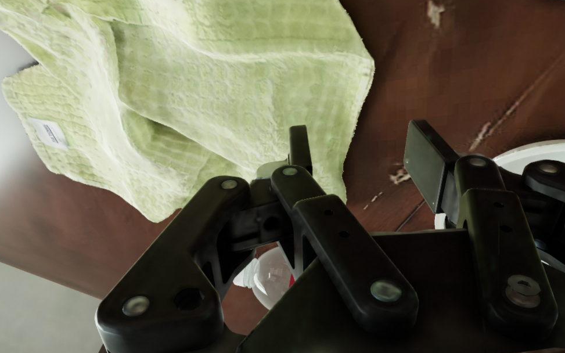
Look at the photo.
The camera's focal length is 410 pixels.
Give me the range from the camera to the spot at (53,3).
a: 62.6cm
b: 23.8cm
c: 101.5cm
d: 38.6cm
b: 23.8cm
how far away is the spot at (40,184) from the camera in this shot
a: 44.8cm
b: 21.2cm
a: 44.8cm
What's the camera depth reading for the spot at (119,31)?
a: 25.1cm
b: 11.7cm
a: 25.1cm
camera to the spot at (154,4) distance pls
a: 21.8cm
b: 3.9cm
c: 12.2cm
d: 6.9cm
a: 21.8cm
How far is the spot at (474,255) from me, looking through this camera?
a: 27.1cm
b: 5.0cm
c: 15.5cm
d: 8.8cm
d: 8.8cm
